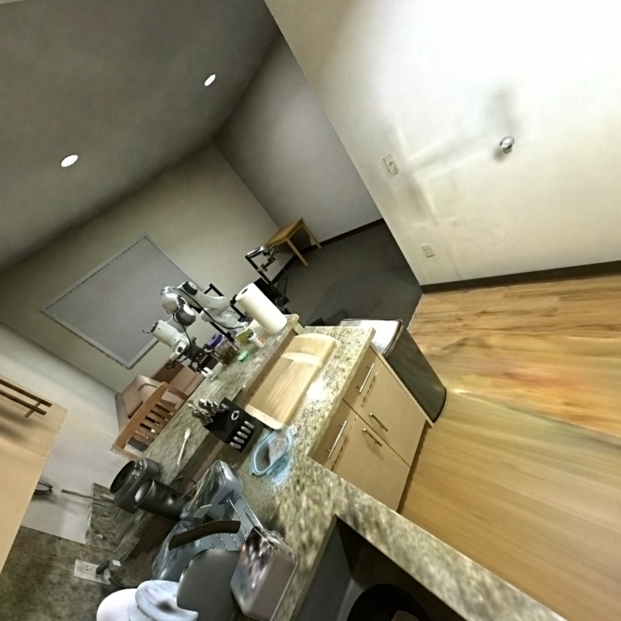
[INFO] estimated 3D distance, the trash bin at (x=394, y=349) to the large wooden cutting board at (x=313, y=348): 0.41 meters
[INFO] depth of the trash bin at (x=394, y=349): 1.27 meters
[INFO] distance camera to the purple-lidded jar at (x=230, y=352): 1.45 meters
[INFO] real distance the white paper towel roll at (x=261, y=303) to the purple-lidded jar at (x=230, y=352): 0.36 meters
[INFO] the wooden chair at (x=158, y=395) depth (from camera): 1.77 meters
